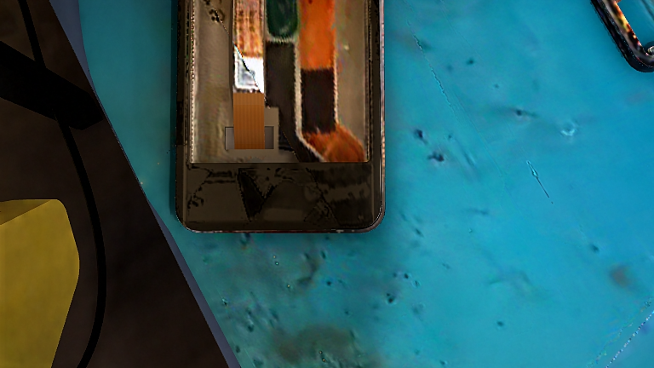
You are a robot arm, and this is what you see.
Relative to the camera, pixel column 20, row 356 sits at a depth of 7.9 cm.
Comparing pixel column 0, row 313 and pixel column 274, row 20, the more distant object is pixel column 274, row 20.
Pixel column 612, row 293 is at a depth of 21.4 cm.
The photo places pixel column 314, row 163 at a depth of 20.7 cm.
